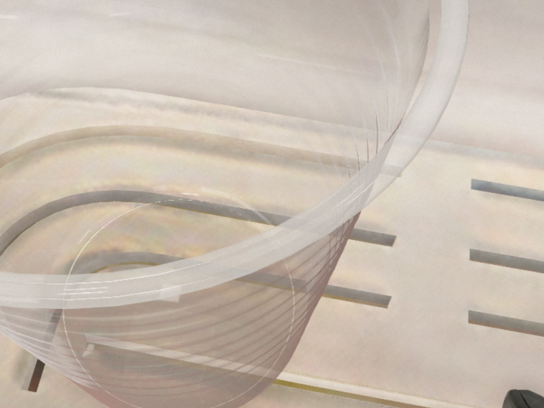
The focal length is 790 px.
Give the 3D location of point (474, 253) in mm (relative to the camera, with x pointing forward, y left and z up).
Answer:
(154, -39, -10)

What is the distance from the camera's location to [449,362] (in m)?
0.141

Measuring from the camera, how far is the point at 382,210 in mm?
155

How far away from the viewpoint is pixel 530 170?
163 mm

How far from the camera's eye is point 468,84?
0.564ft

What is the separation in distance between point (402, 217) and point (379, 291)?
0.056 feet

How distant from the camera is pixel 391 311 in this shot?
144mm

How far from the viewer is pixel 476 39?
16.5 centimetres

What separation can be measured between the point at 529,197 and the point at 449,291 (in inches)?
1.22

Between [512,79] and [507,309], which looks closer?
[507,309]

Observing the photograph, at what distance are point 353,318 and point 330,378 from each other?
0.012m

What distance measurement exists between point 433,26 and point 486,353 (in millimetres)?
67

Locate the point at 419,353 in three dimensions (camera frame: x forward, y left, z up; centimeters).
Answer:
(14.1, -2.6, -2.6)

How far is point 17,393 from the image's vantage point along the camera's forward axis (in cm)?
13.1

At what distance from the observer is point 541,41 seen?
163 mm

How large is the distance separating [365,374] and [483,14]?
76 mm

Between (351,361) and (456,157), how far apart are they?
0.050 metres

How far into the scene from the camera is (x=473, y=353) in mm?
142

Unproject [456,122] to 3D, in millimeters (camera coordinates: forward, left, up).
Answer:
(171, -40, 18)

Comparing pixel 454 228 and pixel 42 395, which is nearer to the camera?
pixel 42 395

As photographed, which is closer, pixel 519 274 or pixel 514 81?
pixel 519 274
